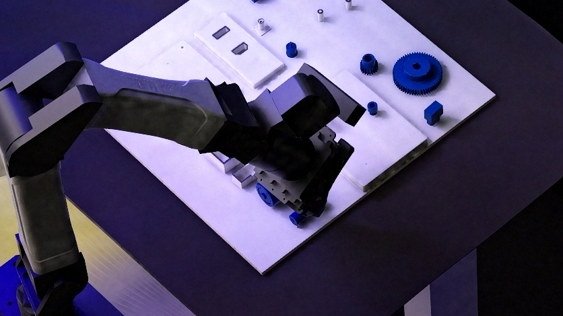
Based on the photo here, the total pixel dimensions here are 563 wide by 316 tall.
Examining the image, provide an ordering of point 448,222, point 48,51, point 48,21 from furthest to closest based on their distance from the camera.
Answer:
1. point 48,21
2. point 448,222
3. point 48,51

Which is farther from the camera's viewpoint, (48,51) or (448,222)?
(448,222)

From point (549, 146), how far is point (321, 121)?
0.382 meters

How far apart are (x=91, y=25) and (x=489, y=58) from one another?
0.511m

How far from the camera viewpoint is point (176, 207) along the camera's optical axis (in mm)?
3338

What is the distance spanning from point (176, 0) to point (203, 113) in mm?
547

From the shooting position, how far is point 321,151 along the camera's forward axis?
318.8 cm

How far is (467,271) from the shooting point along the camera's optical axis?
340.2 cm

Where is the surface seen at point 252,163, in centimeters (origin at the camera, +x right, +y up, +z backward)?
(-3.3, -0.6, -311.1)

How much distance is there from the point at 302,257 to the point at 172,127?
0.346m

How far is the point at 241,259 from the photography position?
3286 millimetres

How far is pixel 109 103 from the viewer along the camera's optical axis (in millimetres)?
2923

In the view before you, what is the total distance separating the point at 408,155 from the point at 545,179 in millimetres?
168

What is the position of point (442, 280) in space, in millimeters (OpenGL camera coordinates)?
(197, -150, -3364)

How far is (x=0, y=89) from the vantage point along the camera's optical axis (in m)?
2.941

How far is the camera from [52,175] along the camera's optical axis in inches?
117.55

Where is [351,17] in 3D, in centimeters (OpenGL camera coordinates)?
(8.9, 17.9, -348.6)

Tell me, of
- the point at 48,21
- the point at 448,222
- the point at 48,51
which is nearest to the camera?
the point at 48,51

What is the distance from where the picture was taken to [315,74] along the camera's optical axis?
3.177 metres

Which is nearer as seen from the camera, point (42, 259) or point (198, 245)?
point (42, 259)

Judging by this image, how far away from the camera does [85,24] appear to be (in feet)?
11.541

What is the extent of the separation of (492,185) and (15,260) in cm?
58.2
